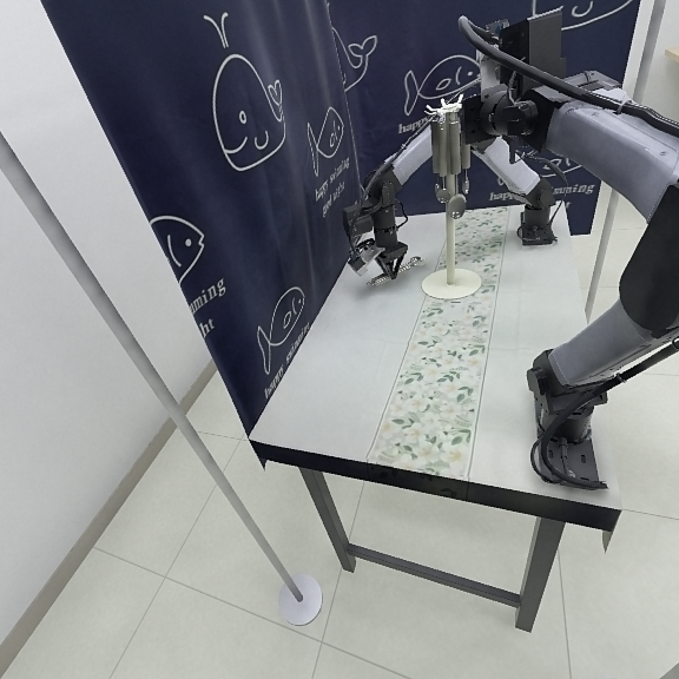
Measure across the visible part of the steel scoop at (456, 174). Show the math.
Physical span ≈ 20.7 cm
Edge pixels: (456, 120), (456, 218)
Span in the image = 218 - 120 = 98 px
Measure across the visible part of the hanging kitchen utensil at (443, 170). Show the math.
Physical span ≈ 17.2 cm
Edge pixels: (443, 117), (443, 202)
Span in the image = 202 - 117 = 85 px
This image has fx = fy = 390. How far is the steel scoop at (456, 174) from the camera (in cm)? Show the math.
Distance from the camera = focal length * physical span / span in the image = 390 * 20.7 / 98 = 82.4 cm
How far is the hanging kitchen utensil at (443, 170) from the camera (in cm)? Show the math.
Distance from the camera = focal length * physical span / span in the image = 390 * 17.2 / 85 = 78.9 cm
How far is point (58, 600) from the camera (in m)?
1.426
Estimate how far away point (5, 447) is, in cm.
126.9
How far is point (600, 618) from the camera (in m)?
1.000
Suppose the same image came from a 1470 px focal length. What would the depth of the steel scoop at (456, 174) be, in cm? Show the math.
Distance from the camera = focal length * physical span / span in the image = 1470 * 20.7 / 98 = 310.5 cm
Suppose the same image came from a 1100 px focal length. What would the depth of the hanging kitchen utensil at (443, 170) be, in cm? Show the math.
Distance from the camera = focal length * physical span / span in the image = 1100 * 17.2 / 85 = 222.6 cm
